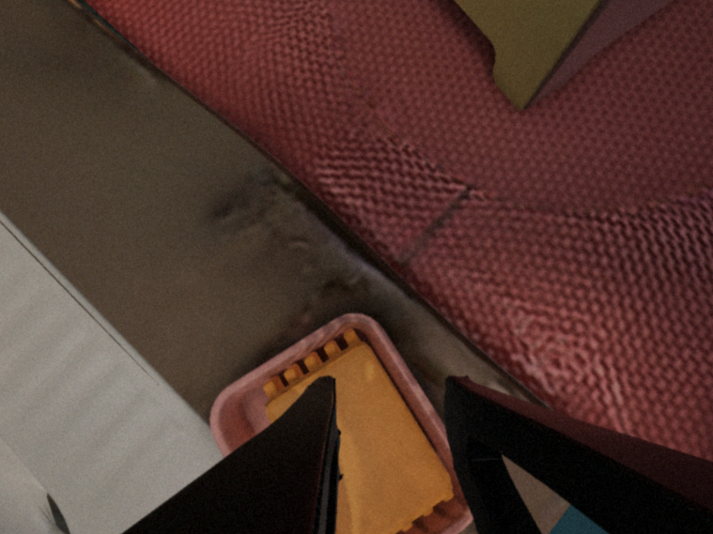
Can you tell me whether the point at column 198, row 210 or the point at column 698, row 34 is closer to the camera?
the point at column 198, row 210
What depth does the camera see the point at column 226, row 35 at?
24.4 cm
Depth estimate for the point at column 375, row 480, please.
14.8 cm
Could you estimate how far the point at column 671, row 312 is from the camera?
23.4 cm
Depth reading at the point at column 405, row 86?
24.7 cm
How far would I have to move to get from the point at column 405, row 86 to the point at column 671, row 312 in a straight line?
26.1 cm
